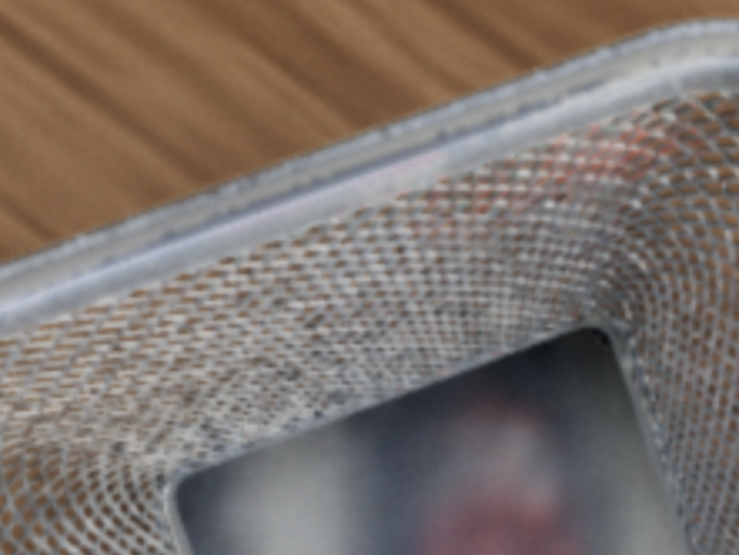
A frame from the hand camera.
**Estimate, in the real 3D scene, the distance from the grey mesh pen holder at column 479, row 473 to the point at column 68, row 322. (Unit: mm)**
103

**Estimate, in the real 3D scene, the distance from the point at column 697, row 85 to the point at column 145, row 305. (Unit: mm)**
47

**Estimate, in the real 3D scene, the distance from the point at column 295, row 122 to the point at column 657, row 459. (Unit: mm)**
70

**Estimate, in the real 3D scene, the distance from the point at column 543, row 406 to the point at column 125, row 48. (Unit: mm)**
79

**Given the point at column 145, row 305 and the grey mesh pen holder at column 479, row 473, return the one closer to the camera.**
point at column 145, row 305

**At what distance from the camera does the point at column 125, row 48 appear, in mm?**
221

**Is the point at column 697, row 85 farther from the camera than the point at column 543, row 406, or is it the other way around?**
point at column 543, row 406

**what depth is the point at column 657, row 459 at
(Unit: mm)**
205

